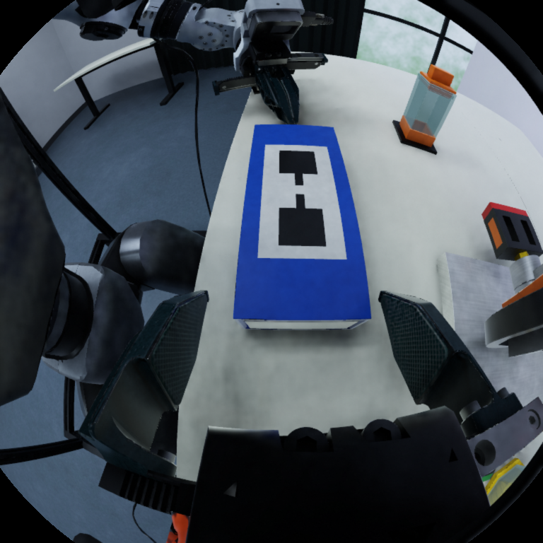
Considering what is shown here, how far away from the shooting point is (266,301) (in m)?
0.103

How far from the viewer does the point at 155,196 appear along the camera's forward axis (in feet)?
4.078

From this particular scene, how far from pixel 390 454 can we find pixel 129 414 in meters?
0.061

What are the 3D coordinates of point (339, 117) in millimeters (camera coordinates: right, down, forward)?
(77, -175, 214)

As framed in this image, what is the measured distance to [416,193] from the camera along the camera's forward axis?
168 mm

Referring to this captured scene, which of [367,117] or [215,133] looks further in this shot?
[215,133]

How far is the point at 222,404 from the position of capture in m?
0.112

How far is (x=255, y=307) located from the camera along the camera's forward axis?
0.102m

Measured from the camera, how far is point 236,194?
16.7cm

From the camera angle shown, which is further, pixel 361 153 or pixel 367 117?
pixel 367 117

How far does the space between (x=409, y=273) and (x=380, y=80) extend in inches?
15.13

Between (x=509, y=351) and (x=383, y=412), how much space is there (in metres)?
0.079

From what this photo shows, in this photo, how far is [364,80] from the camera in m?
0.275

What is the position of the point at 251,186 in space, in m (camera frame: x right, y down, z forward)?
(-0.012, -0.050, 0.130)

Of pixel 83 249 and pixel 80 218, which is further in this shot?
pixel 80 218

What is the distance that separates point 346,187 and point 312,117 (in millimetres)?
145

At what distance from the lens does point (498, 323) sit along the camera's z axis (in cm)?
6.5
